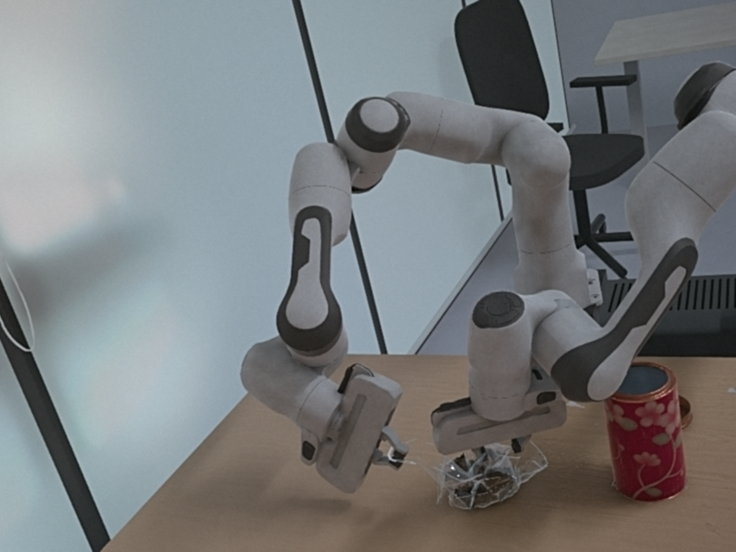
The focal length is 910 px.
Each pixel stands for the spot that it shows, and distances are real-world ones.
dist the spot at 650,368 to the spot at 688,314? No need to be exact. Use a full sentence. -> In the real scene, the spot at 650,368 and the spot at 688,314 are separated by 0.7 m, point to point.
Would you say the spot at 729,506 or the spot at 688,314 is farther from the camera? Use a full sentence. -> When the spot at 729,506 and the spot at 688,314 are compared by camera distance, the farther is the spot at 688,314.
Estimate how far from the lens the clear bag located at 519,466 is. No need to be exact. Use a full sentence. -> From the lens, the clear bag located at 519,466 is about 1.4 m away.
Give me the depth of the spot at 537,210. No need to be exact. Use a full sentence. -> The distance between the lens and the spot at 537,210 is 1.7 m.
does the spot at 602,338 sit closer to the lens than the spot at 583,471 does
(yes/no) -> Yes
